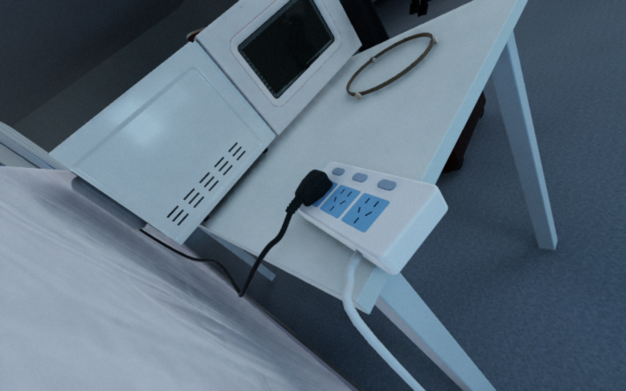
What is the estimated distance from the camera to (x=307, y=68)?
0.657 metres

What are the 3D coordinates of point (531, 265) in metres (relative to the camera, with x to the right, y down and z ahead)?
(0.671, 0.217, 0.838)

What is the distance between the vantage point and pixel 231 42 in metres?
0.546

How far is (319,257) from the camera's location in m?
0.295

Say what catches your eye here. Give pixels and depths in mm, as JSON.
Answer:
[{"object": "black power plug", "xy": [319, 179], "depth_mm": 304}, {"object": "roller ring", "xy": [394, 78], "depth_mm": 471}, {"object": "white power strip", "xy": [392, 210], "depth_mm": 235}, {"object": "white microwave", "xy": [220, 116], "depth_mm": 552}]

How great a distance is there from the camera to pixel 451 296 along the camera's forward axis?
0.914 meters

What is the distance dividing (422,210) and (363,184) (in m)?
0.079

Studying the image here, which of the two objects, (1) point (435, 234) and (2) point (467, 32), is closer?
(2) point (467, 32)

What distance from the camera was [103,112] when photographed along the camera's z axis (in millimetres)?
437

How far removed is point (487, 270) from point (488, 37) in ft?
2.521

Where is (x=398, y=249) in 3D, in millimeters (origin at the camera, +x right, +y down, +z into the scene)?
(68, 43, 215)

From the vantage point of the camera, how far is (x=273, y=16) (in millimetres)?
595

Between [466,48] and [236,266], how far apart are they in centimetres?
176.4

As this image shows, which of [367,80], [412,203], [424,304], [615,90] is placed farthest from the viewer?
[615,90]

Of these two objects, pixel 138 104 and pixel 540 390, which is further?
pixel 540 390

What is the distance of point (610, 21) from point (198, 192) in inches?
79.84

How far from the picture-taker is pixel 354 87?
0.588 m

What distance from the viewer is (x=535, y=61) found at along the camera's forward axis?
145.2 centimetres
